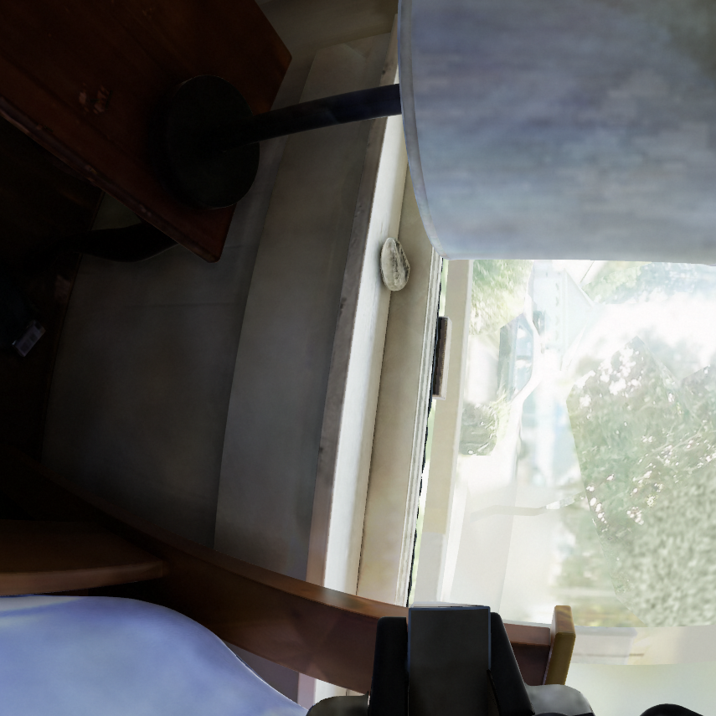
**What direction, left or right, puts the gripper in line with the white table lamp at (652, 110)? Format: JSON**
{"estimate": "right"}

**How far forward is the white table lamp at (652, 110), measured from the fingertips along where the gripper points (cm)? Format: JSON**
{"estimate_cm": 8.3}

